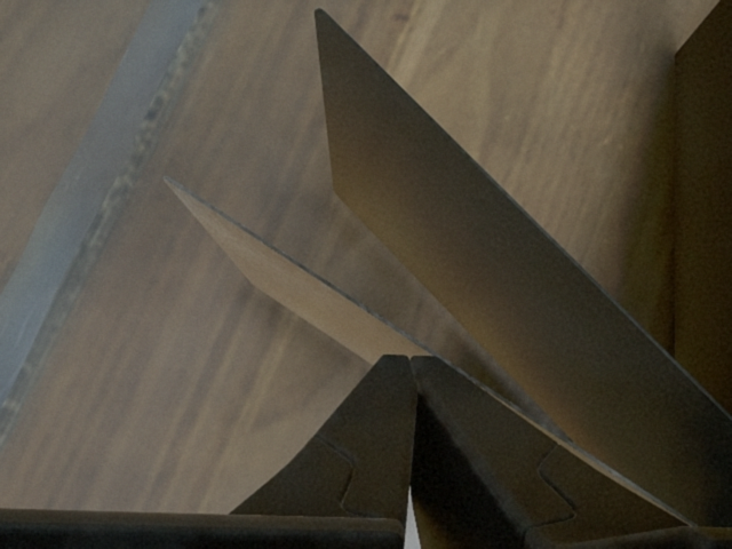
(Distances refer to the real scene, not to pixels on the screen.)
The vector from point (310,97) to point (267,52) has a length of 2.3 cm.
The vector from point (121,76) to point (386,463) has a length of 21.4 cm.
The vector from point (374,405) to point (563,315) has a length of 6.3 cm.
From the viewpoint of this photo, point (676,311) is 23.0 cm away.
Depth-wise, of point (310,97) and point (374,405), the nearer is point (374,405).
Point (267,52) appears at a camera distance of 24.7 cm.
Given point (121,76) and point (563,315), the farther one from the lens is point (121,76).
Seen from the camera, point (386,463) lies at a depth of 7.0 cm.
